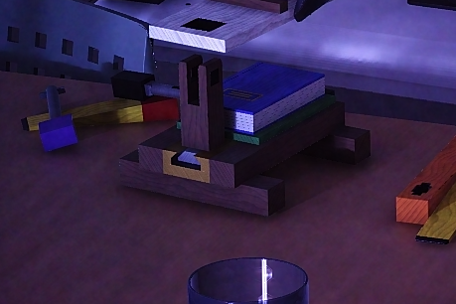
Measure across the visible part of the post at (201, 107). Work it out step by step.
Real span ≈ 7.2 cm
Endpoints: (201, 150), (202, 57)
Span in pixels = √((202 - 201)² + (150 - 57)²) = 93 px
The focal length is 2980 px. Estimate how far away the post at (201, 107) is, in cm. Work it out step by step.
Depth = focal length × real span / span in pixels = 2980 × 7.2 / 93 = 230.7 cm
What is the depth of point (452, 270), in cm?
217.8
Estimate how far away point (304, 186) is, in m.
2.344
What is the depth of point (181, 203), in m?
2.314
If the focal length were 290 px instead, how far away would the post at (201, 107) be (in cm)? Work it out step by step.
Depth = focal length × real span / span in pixels = 290 × 7.2 / 93 = 22.5 cm
